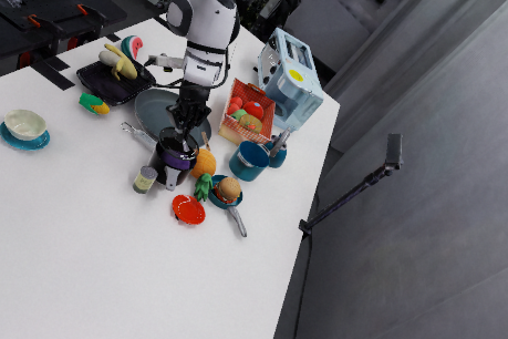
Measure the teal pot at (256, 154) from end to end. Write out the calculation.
Real span ≈ 10.8 cm
Endpoints: (235, 150), (263, 170)
Span in pixels = √((263 - 235)² + (170 - 150)²) = 34 px
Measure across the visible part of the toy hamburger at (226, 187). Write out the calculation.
Real span ≈ 7.1 cm
Endpoints: (222, 180), (234, 201)
Span in pixels = √((234 - 222)² + (201 - 180)²) = 24 px
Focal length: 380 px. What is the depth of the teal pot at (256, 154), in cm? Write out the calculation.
Distance from the camera = focal length · real span / span in pixels = 380 · 10.8 / 34 = 120.7 cm
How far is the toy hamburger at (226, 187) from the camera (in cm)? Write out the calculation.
Distance from the camera = focal length · real span / span in pixels = 380 · 7.1 / 24 = 112.4 cm
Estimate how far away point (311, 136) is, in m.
1.68
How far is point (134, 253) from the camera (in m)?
0.85
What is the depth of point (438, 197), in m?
1.53
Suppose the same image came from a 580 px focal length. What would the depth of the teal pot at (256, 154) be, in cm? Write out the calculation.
Distance from the camera = focal length · real span / span in pixels = 580 · 10.8 / 34 = 184.2 cm
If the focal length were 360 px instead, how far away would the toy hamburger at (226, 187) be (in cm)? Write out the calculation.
Distance from the camera = focal length · real span / span in pixels = 360 · 7.1 / 24 = 106.5 cm
